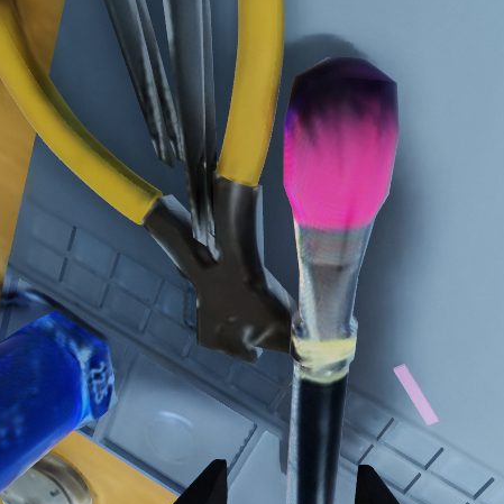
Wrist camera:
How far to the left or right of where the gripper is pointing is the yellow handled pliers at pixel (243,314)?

I'd say 1.3cm left.

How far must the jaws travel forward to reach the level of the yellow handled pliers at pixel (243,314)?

About 1.8cm, forward only.

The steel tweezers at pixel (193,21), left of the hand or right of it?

Left for the steel tweezers at pixel (193,21).

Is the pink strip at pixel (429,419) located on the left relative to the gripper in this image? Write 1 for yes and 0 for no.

0

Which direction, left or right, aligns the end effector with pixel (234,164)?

I'd say left.

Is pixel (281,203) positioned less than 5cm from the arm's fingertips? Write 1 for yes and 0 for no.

0

